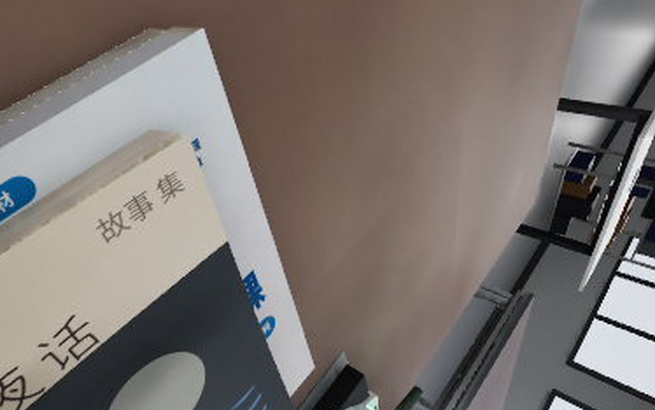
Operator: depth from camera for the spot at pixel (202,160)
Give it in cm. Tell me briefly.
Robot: Roughly 17.3 cm.
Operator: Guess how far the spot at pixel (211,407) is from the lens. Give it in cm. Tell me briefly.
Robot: Looks like 20.3 cm.
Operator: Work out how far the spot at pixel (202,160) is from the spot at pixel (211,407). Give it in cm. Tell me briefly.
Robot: Approximately 12.1 cm.
